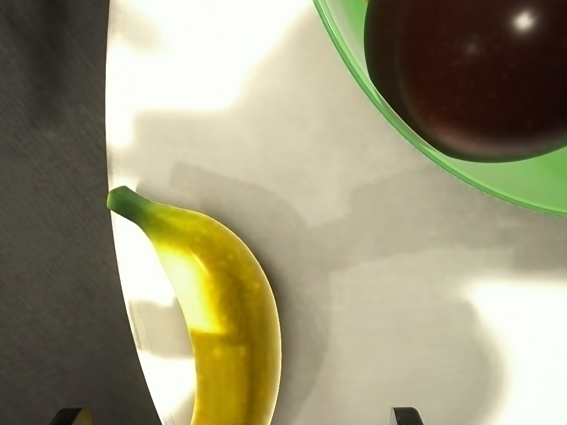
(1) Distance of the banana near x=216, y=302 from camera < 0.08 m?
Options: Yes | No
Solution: No
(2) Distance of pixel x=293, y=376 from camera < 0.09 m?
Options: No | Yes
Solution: No
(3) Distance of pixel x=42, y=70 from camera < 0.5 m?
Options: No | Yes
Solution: No
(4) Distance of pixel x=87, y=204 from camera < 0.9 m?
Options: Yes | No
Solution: No
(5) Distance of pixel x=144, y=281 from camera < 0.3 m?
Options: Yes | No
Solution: Yes
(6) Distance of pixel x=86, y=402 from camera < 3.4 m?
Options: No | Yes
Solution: Yes
